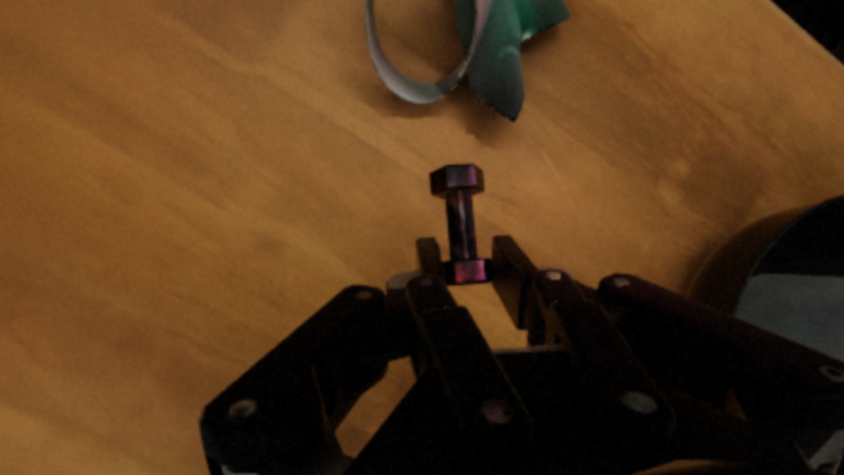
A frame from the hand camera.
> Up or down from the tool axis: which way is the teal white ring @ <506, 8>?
up
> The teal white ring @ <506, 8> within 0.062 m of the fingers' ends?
no
